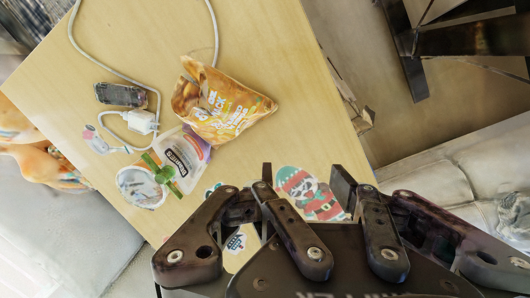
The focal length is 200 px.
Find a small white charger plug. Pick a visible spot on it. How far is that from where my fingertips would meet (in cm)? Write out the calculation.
Where the fingertips would meet: pixel (300, 172), depth ≈ 17.1 cm
Small white charger plug: pixel (138, 120), depth ≈ 31.6 cm
Ahead = object depth - fingertip depth = 31.6 - 17.1 = 14.5 cm
Right of the fingertips ≈ -22.5 cm
Down from the fingertips ≈ -6.4 cm
Straight-line distance = √(ahead² + right² + down²) = √(14.5² + (-22.5)² + (-6.4)²) = 27.5 cm
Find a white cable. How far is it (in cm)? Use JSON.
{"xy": [74, 13], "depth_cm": 28.4}
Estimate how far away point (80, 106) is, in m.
0.349
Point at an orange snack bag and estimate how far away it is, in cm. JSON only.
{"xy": [216, 111], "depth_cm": 23.3}
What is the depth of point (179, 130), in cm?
29.5
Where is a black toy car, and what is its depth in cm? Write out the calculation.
Location: (121, 94)
Opposite edges: (94, 91), (147, 99)
Span in pixels = √((147 - 94)² + (99 - 91)²) = 54 px
Actual span ≈ 7.8 cm
Depth = focal length × actual span / span in pixels = 200 × 7.8 / 54 = 28.9 cm
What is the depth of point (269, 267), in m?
0.071
